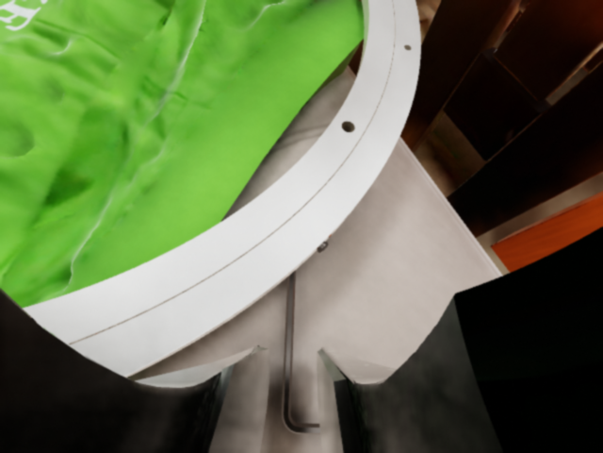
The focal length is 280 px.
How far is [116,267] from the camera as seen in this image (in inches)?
4.76

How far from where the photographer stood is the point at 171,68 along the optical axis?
0.176m

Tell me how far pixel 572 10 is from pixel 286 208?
0.448m

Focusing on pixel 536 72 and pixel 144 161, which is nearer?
pixel 144 161

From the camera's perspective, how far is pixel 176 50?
18.0 cm

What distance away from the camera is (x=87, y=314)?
80mm

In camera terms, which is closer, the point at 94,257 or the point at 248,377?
the point at 248,377

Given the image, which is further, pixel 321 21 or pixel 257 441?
pixel 321 21

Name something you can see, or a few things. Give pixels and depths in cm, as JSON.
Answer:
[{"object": "thin bent rod", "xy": [290, 423], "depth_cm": 10.5}, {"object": "circular frame ring", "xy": [224, 266], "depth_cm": 9.0}]

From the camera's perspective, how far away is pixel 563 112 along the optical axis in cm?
36.9

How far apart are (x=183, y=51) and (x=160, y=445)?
205 mm

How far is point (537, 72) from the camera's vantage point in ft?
1.239

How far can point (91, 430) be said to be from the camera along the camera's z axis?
2.2cm

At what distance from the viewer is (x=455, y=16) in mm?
445

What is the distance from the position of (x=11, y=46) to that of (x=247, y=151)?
148 millimetres

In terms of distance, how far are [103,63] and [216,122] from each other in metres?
0.085

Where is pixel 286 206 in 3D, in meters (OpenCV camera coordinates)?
(-0.005, -0.007, 0.101)

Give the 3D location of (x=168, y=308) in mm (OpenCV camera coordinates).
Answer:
(-39, 24, 84)
